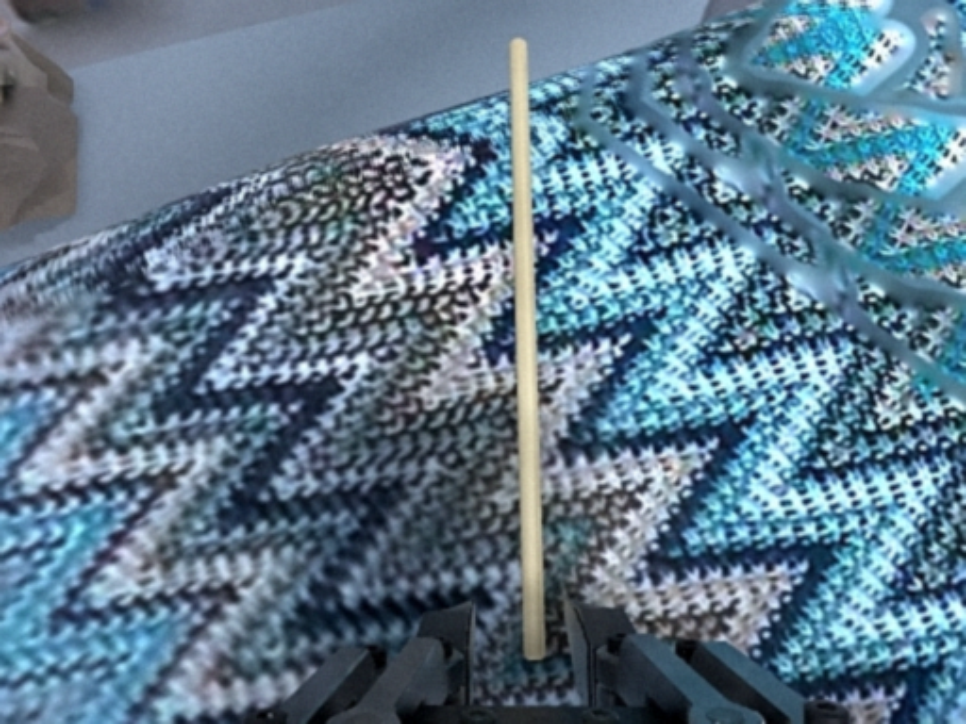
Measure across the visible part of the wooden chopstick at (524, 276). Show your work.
Physical span ≈ 19.6 cm
Endpoints: (518, 38), (534, 659)
Span in pixels = √((534 − 518)² + (659 − 38)²) = 621 px
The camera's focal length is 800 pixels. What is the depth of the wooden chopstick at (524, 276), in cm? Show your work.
Distance from the camera = focal length × physical span ÷ span in pixels = 800 × 19.6 ÷ 621 = 25.2 cm
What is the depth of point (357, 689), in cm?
13.7
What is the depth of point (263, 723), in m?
0.11
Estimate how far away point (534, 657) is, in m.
0.23
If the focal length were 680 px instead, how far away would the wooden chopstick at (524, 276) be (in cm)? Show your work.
Distance from the camera = focal length × physical span ÷ span in pixels = 680 × 19.6 ÷ 621 = 21.5 cm
